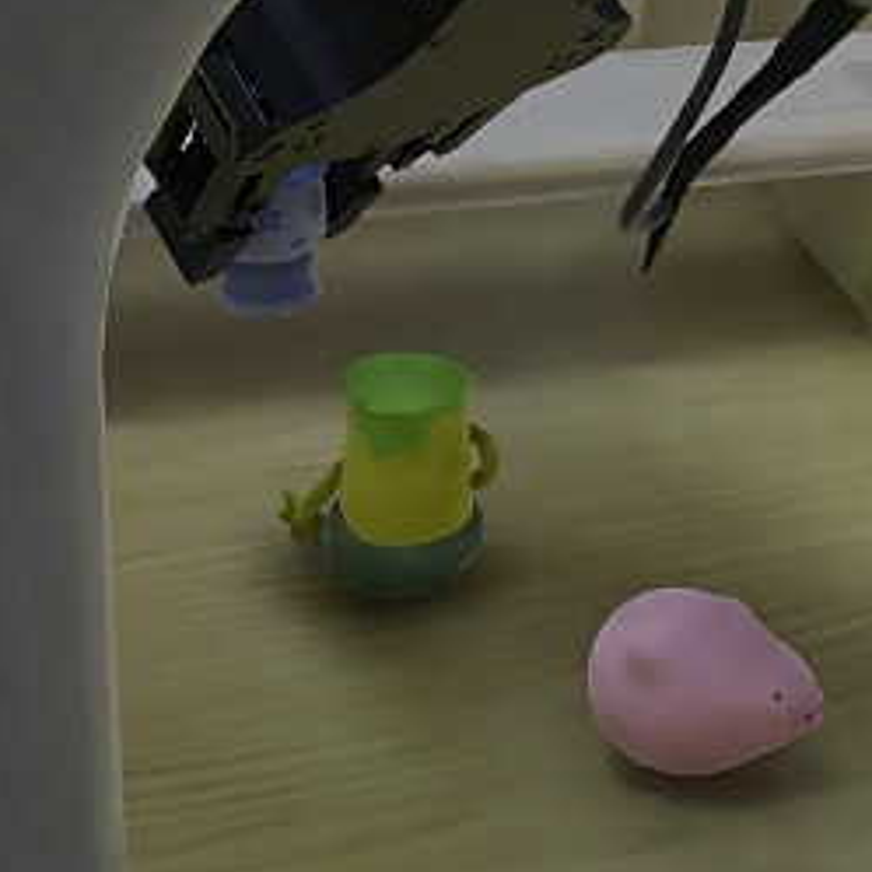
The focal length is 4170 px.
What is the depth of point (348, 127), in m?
0.728
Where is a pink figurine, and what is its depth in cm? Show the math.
Position in the image: (723, 677)
Edges: (616, 609), (759, 752)
Size in the image = sqrt((759 - 616)**2 + (752 - 609)**2) = 202 px
Actual size ~ 3.6 cm
Distance = focal length * actual size / size in the image = 4170 * 3.6 / 202 = 74.3 cm
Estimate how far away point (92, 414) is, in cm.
33.7
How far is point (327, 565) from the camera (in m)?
0.823
